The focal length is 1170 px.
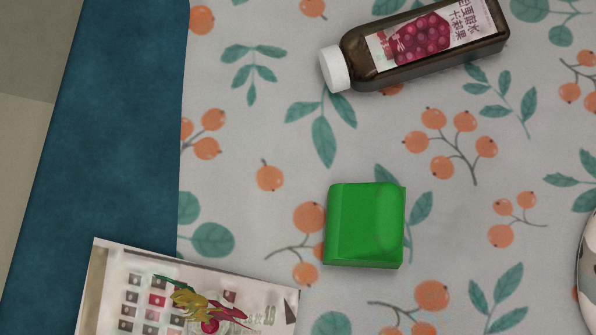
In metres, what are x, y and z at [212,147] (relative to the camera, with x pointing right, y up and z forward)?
(-0.076, 0.018, 1.033)

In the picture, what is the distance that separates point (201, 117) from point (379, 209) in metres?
0.187

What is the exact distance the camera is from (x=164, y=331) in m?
0.987

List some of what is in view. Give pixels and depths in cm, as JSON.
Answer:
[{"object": "dark brown bottle", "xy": [456, 35], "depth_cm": 101.9}, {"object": "green toy block", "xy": [379, 242], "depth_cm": 95.8}]

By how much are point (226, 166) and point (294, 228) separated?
0.081 metres

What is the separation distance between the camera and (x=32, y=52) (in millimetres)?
1829

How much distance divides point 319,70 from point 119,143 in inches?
7.45

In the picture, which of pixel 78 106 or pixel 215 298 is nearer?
pixel 215 298

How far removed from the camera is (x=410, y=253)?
1018 mm

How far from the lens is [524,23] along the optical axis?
1.073 metres

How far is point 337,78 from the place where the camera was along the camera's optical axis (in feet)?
3.328

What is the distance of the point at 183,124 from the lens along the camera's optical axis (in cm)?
103.6

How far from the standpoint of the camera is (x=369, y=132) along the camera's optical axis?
104.2 cm

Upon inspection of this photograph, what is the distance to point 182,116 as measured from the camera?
3.406 ft

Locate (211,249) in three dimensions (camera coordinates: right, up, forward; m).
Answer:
(-0.075, -0.071, 1.011)

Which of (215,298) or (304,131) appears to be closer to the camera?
(215,298)

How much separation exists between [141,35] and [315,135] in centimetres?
18.1
